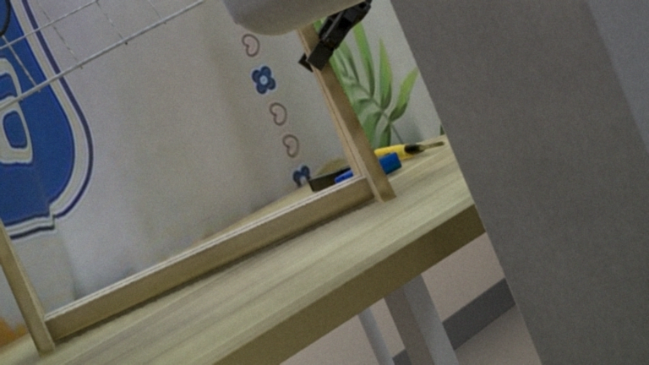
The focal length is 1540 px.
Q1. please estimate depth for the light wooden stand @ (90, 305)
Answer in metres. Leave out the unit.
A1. 1.46

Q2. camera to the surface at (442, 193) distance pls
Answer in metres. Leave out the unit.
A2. 1.37

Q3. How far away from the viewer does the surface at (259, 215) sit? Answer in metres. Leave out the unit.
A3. 1.81

